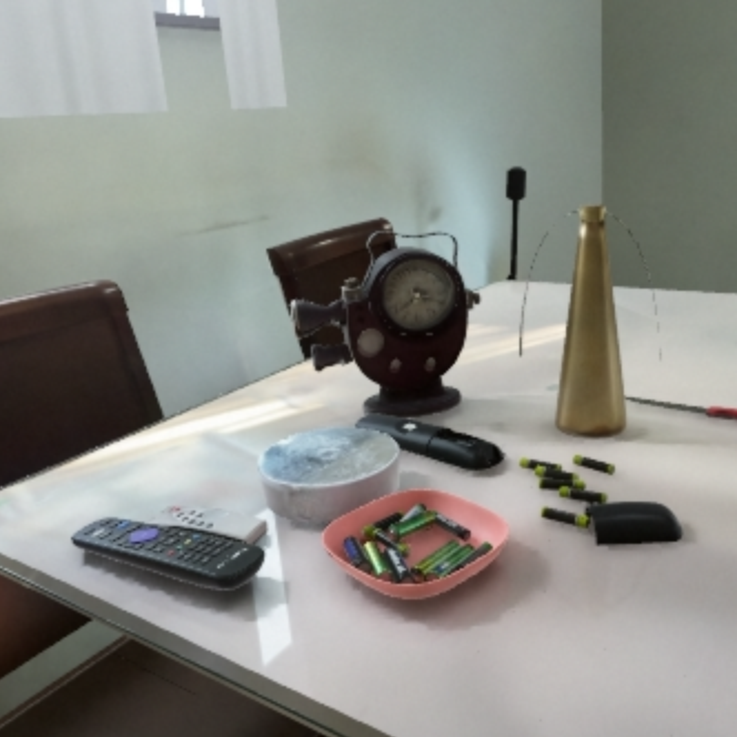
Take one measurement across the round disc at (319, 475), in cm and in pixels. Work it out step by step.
Real size: about 13.4 cm
Endpoints: (262, 487), (399, 460)
Size in pixels = sqrt((399 - 262)^2 + (487 - 460)^2) = 140 px
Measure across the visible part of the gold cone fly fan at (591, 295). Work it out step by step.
Real size: about 25.6 cm
Endpoints: (591, 204), (591, 439)
Size in pixels = 439 - 204 = 235 px
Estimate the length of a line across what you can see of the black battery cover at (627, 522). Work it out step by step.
Real size: about 7.1 cm
Endpoints: (595, 524), (679, 520)
Size in pixels = sqrt((679 - 595)^2 + (524 - 520)^2) = 84 px
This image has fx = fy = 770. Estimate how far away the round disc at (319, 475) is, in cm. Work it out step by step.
Depth = focal length * real size / size in pixels = 770 * 13.4 / 140 = 73.7 cm
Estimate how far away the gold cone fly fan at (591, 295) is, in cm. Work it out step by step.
Depth = focal length * real size / size in pixels = 770 * 25.6 / 235 = 83.9 cm
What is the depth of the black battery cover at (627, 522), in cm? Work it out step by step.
Depth = focal length * real size / size in pixels = 770 * 7.1 / 84 = 65.1 cm
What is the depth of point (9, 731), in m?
0.952
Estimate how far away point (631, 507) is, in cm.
66.1
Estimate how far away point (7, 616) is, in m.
0.993
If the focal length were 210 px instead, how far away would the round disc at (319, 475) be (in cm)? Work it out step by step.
Depth = focal length * real size / size in pixels = 210 * 13.4 / 140 = 20.1 cm
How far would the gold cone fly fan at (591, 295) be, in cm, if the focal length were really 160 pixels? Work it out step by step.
Depth = focal length * real size / size in pixels = 160 * 25.6 / 235 = 17.4 cm
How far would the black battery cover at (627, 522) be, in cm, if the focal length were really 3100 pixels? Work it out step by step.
Depth = focal length * real size / size in pixels = 3100 * 7.1 / 84 = 262.0 cm
